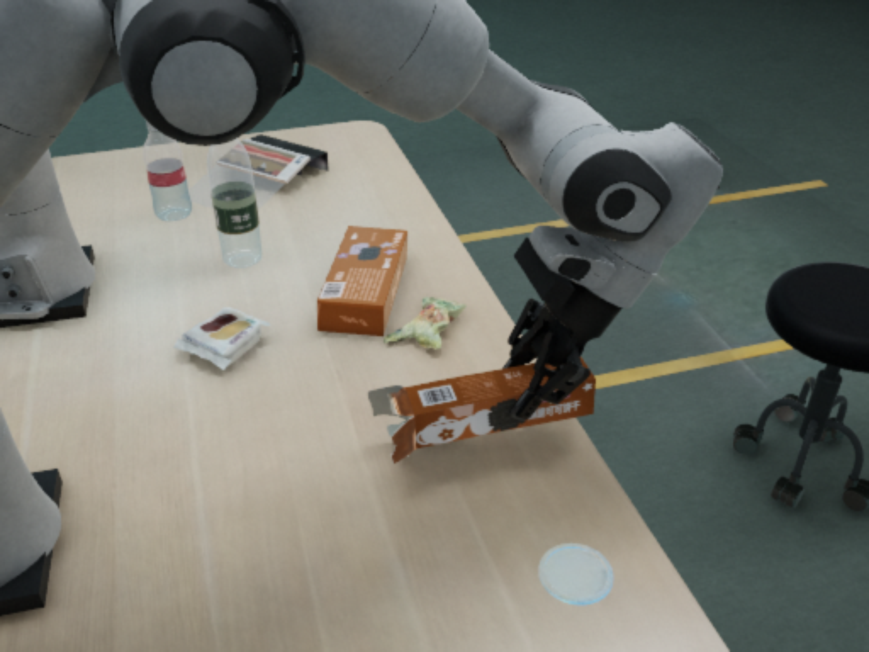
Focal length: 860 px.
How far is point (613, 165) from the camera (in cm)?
77.9
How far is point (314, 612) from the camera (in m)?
0.829
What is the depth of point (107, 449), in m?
1.010
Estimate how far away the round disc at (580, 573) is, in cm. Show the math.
Physical span: about 7.4 cm
Opposite edges: (538, 573), (612, 573)
Apparent span = 612 - 538 = 74 px
Distance from the camera = focal length * physical span / apparent span = 860 * 7.4 / 74 = 86.0 cm
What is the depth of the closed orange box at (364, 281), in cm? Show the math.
Physical span: about 10.0 cm
Opposite edges: (329, 270), (396, 291)
Apparent span = sqrt((396 - 329)^2 + (291 - 270)^2) = 70 px
Distance from the camera = focal length * physical span / apparent span = 860 * 10.0 / 70 = 122.9 cm
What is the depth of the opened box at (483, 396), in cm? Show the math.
Physical span: about 6.8 cm
Opposite edges: (478, 373), (492, 432)
Apparent span = sqrt((492 - 478)^2 + (432 - 373)^2) = 61 px
Distance from the camera = focal length * physical span / apparent span = 860 * 6.8 / 61 = 95.9 cm
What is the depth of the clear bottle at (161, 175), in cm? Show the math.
Physical span: about 6.0 cm
Opposite edges: (147, 178), (184, 171)
Apparent span = sqrt((184 - 147)^2 + (178 - 171)^2) = 38 px
Distance from the camera = focal length * physical span / apparent span = 860 * 6.0 / 38 = 135.8 cm
